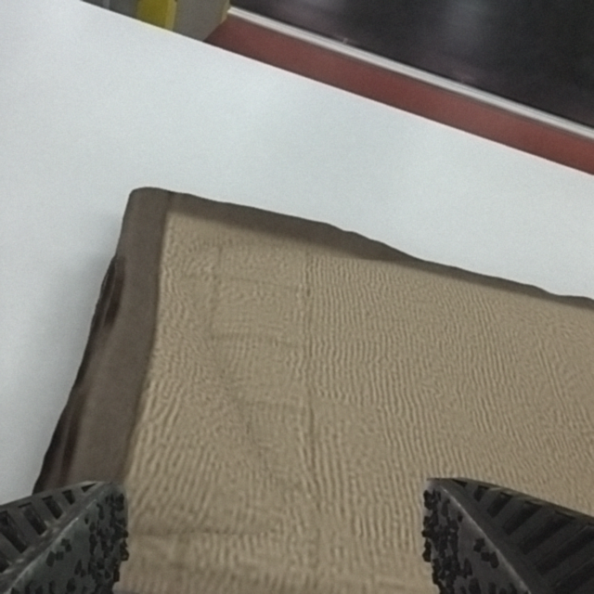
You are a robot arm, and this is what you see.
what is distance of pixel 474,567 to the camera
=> 7.6 centimeters
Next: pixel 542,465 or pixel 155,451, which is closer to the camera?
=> Pixel 155,451
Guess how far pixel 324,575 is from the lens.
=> 18.5 centimeters
